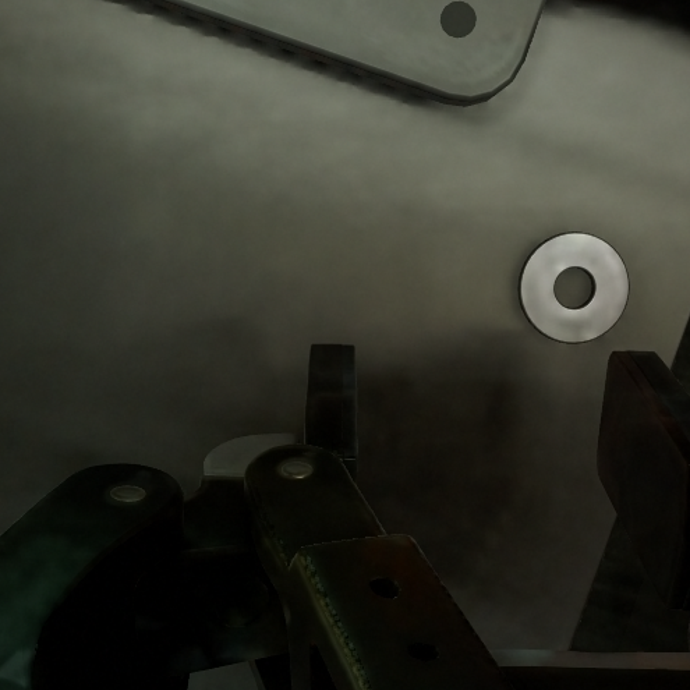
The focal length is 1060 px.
fingers to the washer near 594,326 forward along the gripper's axis (inches) ... 0.9
the surface at 541,513 forward distance from tips along the tool axis (inches) ... 0.6
required lateral move for the washer near 594,326 ... right
